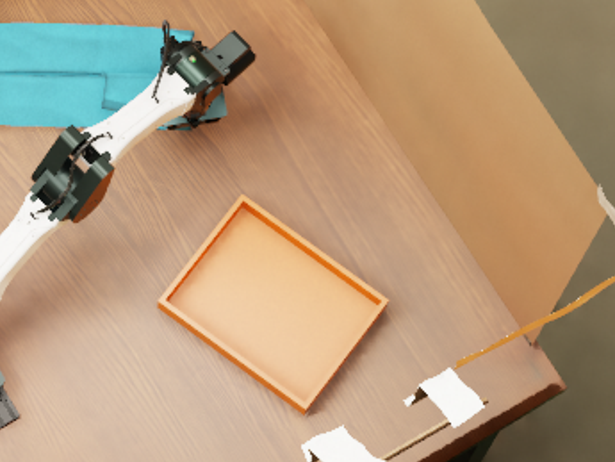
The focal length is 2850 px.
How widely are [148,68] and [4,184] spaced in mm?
293

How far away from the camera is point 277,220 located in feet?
14.43

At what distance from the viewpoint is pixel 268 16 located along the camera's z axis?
453.4 cm

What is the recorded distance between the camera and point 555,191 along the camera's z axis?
3891mm

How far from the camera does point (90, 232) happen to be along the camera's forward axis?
4413 mm

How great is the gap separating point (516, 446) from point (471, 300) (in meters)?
0.76

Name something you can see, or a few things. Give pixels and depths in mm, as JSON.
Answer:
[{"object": "box", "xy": [300, 327], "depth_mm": 4387}]

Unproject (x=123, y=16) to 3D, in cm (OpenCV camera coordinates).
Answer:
(-29.1, -33.9, 451.8)

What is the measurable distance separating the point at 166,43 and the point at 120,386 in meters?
0.55

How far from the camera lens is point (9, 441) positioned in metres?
4.31

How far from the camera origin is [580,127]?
208.78 inches

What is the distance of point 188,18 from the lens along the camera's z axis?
14.844ft

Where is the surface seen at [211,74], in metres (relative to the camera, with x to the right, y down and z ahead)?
(-0.140, -0.229, 4.158)

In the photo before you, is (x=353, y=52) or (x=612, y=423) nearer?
(x=353, y=52)

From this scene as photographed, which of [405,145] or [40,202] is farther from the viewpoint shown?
[405,145]

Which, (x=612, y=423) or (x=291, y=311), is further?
(x=612, y=423)

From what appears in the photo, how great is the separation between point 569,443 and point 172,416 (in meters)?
1.05

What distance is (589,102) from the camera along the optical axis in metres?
5.32
